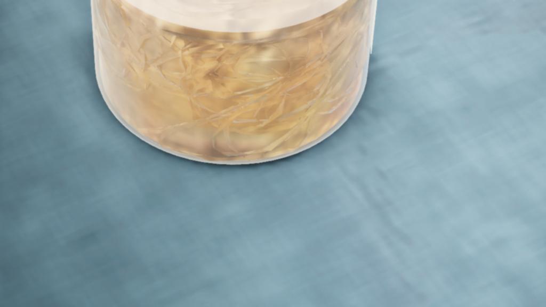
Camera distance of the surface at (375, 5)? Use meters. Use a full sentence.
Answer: From the lens, the surface at (375, 5) is about 0.472 m away.
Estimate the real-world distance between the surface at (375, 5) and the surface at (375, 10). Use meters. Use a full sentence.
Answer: The actual distance between the surface at (375, 5) and the surface at (375, 10) is close to 0.004 m.
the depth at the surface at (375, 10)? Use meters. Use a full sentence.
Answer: The range from the camera to the surface at (375, 10) is 0.469 m.
